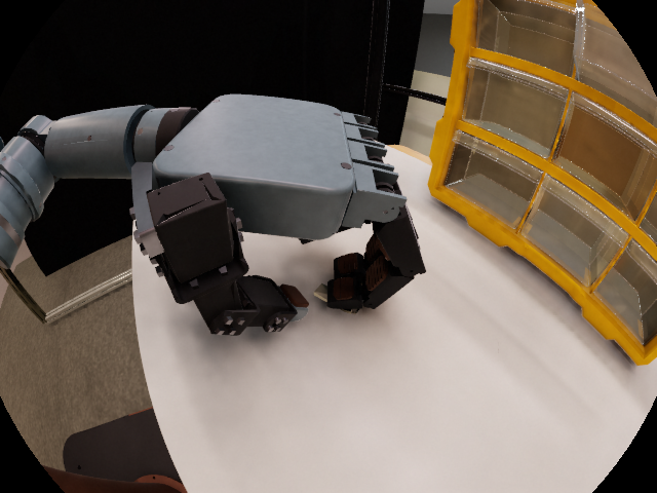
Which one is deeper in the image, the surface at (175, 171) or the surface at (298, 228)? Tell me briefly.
The surface at (298, 228) is further.
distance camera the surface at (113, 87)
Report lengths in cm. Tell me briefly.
Roughly 68.6 centimetres from the viewpoint.
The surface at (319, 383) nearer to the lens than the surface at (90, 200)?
Yep.
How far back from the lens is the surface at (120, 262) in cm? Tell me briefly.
Around 100.4 centimetres.
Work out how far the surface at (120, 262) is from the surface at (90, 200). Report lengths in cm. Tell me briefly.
They're about 39.2 centimetres apart.
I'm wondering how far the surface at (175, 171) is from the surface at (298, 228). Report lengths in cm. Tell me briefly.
It comes to 5.7 centimetres.
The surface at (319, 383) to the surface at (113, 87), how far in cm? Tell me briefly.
approx 142.4 centimetres
